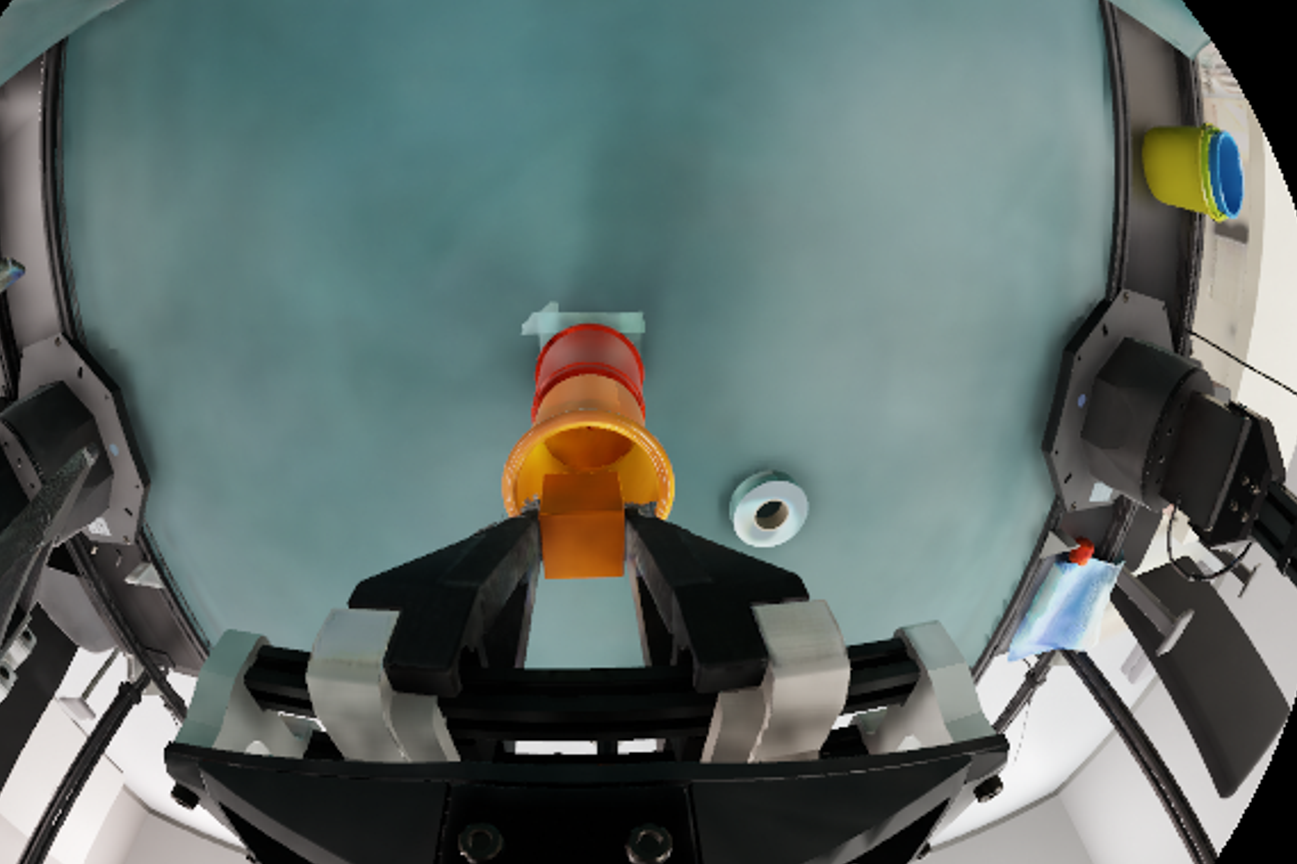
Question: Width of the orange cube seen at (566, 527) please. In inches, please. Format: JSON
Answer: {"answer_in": 0.9}

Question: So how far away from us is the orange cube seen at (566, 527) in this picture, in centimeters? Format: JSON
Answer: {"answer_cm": 14.6}

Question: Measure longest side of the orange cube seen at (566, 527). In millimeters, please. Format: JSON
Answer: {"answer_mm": 34}

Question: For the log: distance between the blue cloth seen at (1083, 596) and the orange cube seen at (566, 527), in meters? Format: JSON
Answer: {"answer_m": 0.623}

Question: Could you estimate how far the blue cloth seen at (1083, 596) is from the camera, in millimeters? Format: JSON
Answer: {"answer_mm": 375}

